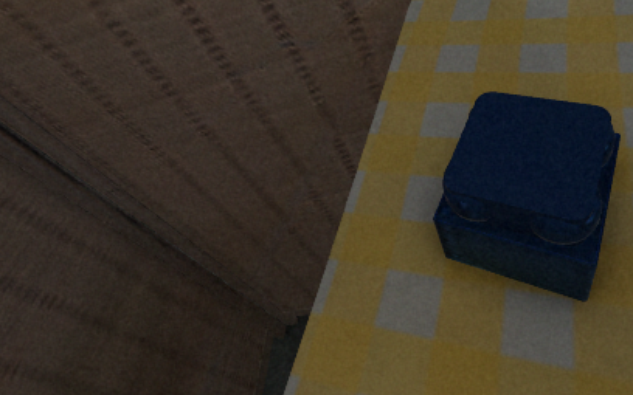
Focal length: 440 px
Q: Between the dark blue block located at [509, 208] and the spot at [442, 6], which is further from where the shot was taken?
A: the spot at [442, 6]
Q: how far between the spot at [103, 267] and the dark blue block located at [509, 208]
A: ~0.584 meters
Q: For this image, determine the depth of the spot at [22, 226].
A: ~0.534 meters
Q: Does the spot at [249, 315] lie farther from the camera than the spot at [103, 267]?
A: yep
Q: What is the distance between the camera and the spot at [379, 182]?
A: ~0.250 meters
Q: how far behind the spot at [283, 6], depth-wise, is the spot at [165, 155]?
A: ~0.170 meters
